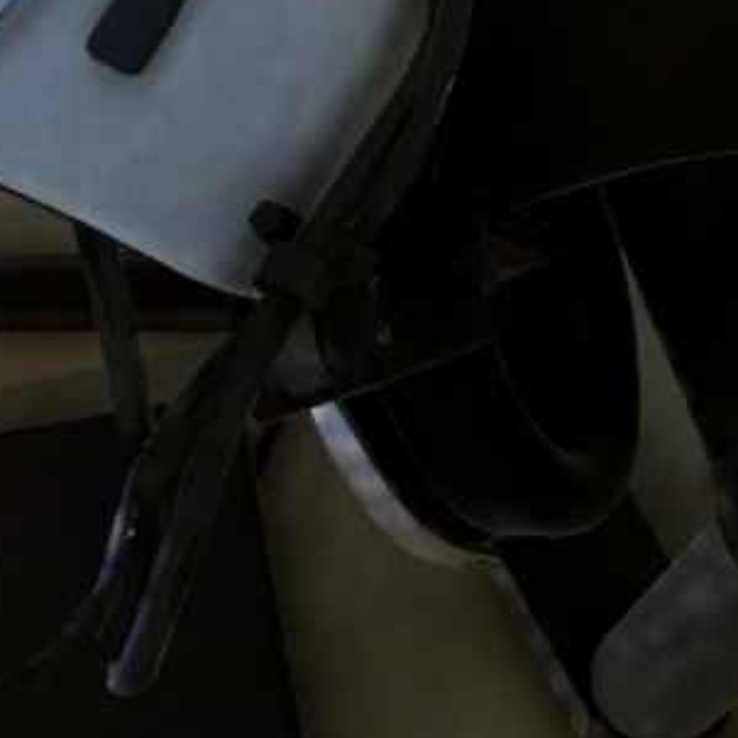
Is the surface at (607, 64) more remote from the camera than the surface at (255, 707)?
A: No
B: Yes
A
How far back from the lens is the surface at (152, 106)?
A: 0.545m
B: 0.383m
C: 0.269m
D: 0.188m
A
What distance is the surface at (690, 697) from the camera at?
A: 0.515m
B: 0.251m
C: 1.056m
C
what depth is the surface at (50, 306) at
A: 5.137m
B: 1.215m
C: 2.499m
B
